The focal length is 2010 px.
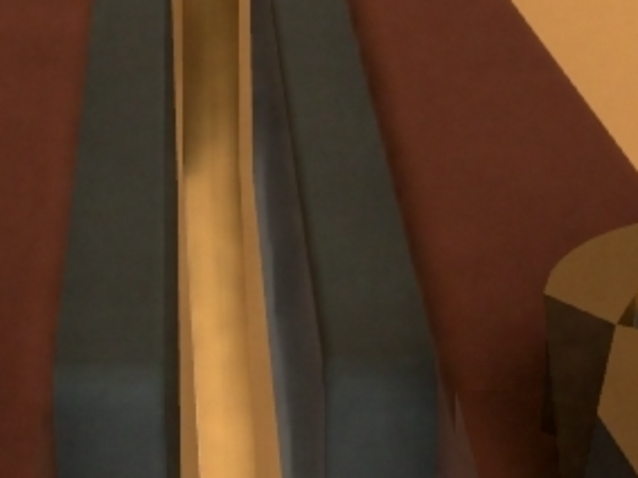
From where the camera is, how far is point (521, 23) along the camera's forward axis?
0.253 feet

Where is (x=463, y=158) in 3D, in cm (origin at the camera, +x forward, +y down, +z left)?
(6.5, -0.3, -0.5)

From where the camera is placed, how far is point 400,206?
2.49 inches

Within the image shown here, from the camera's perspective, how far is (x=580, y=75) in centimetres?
14.7

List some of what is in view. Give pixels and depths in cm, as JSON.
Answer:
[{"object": "straw offcut", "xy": [210, 258], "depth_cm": 11.4}]

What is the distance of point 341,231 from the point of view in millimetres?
62

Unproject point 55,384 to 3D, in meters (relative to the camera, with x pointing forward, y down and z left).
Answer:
(0.054, 0.004, 0.007)

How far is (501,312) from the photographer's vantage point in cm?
5.5

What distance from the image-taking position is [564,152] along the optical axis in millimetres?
65

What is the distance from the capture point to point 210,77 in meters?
0.11

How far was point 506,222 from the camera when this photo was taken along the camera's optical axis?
0.198 feet
